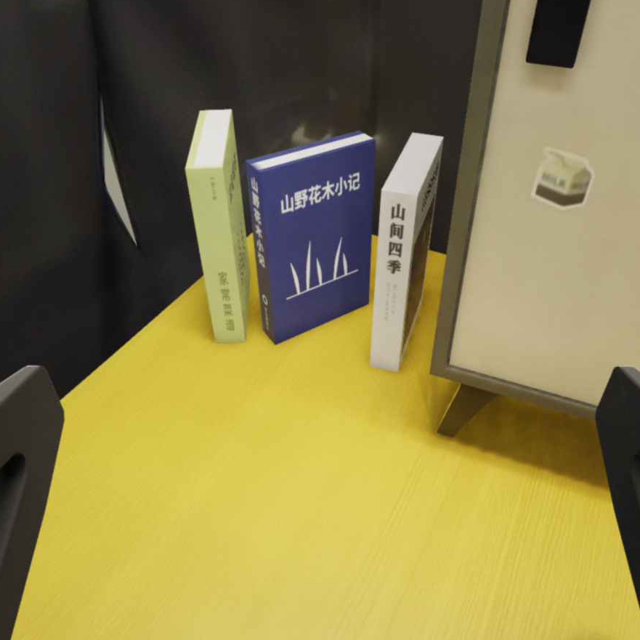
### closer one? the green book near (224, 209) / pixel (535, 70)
Pixel (535, 70).

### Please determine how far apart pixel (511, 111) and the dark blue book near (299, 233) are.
35.0 centimeters.

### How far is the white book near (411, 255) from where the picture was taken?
67.0 centimeters.

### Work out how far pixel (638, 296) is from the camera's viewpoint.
48.7 centimeters.

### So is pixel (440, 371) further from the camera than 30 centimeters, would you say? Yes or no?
Yes.

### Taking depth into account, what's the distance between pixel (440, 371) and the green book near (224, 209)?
30.0 centimeters.

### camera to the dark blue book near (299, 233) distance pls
74.4 centimeters.

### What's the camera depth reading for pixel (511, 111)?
43.7 centimeters.

